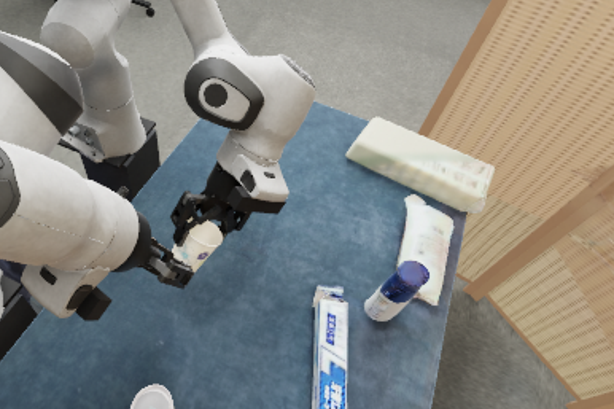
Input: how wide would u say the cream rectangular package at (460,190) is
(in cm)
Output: Roughly 13.2cm.
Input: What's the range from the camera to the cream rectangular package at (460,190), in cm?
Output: It's about 97.4cm away.
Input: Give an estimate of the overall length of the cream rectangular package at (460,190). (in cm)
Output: Somewhere around 31.4cm.
